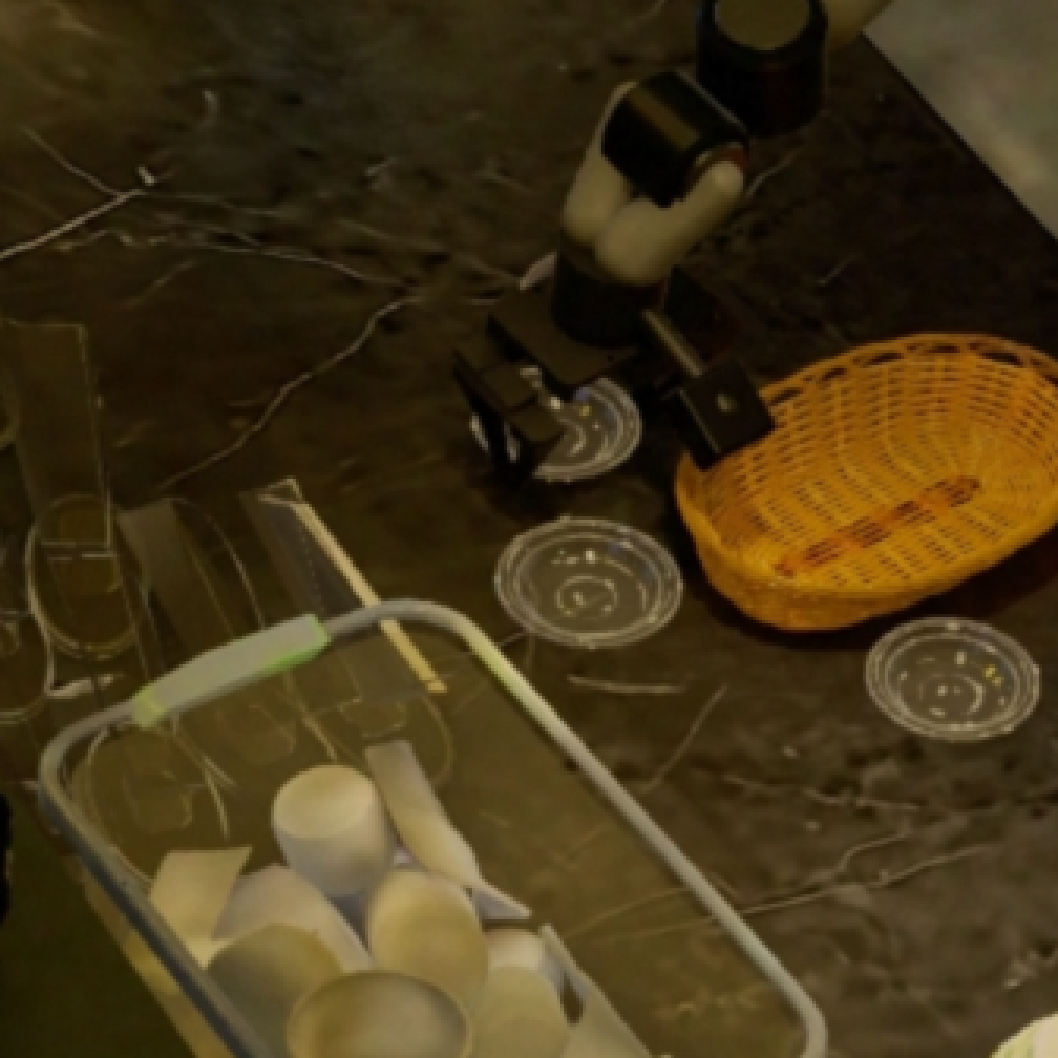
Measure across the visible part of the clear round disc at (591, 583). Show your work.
True size ~ 9.2 cm
Edges: (494, 576), (679, 591)
Size in pixels = sqrt((679 - 494)**2 + (591 - 576)**2) = 186 px
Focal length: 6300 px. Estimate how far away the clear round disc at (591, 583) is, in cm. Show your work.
Depth = focal length * true size / size in pixels = 6300 * 9.2 / 186 = 311.6 cm
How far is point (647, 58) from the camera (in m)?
3.441
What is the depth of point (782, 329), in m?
3.279
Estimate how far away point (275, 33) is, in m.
3.439
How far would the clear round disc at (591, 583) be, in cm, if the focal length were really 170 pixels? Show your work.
Depth = focal length * true size / size in pixels = 170 * 9.2 / 186 = 8.4 cm
